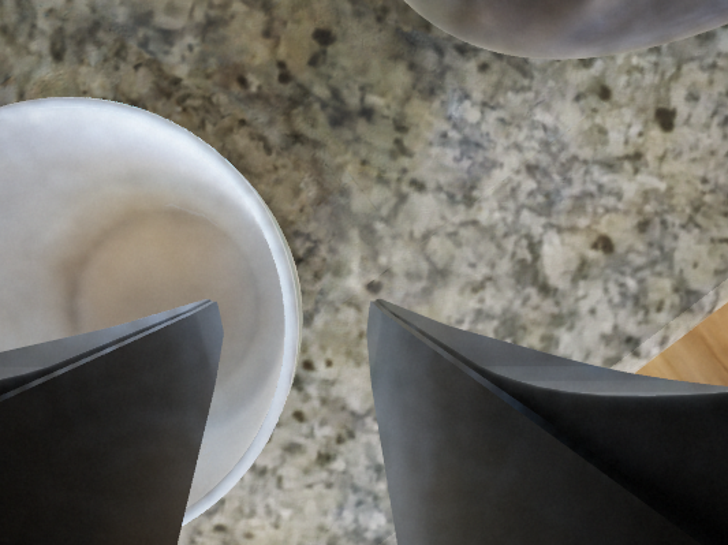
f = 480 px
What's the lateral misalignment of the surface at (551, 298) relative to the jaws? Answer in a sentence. Measured sideways from the fingers, the position of the surface at (551, 298) is 109mm right.
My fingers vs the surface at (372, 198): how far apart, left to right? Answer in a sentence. Compared with the fingertips, the surface at (372, 198) sits off to the side by 30mm right.
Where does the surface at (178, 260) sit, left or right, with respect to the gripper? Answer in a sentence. Relative to the end effector, the surface at (178, 260) falls on the left.
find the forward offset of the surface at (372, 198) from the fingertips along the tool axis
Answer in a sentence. Along the gripper's pointing direction, the surface at (372, 198) lies ahead of the fingertips by 105mm.
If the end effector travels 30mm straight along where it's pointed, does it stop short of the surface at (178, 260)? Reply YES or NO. YES
